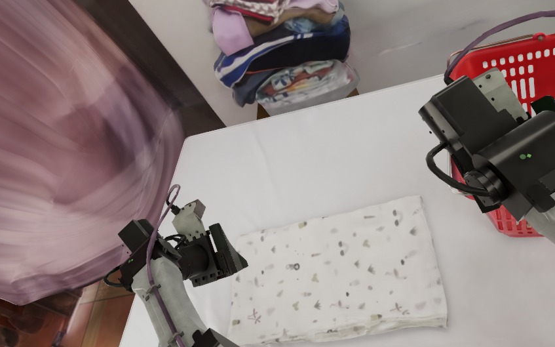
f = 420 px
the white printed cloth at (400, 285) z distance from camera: 877 millimeters
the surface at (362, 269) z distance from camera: 939 millimeters
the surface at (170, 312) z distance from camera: 530 millimeters
